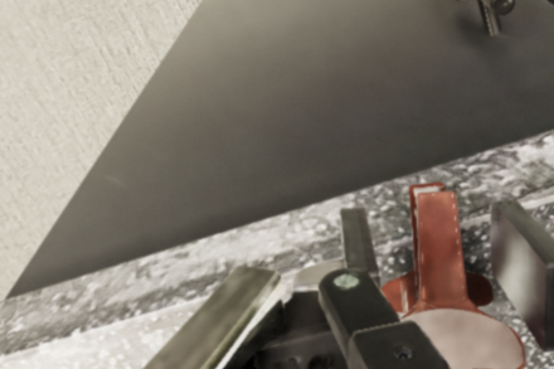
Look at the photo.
Along the tool axis, the point at (x=442, y=28) sits beyond the tool tip by 0.218 m.
Centering the tool tip on the point at (x=442, y=28) calls for a sideways translation of 0.053 m right.
I need to move sideways to line up with the point at (x=102, y=271), and the move is 0.118 m left.
Measured at the fingertips, my distance to the point at (x=418, y=35) is 0.226 m.
The up/down move of the end effector in its own frame that lines it up with the point at (x=102, y=271) is 0.046 m down.
Looking through the camera, the point at (x=102, y=271) is about 0.235 m away.
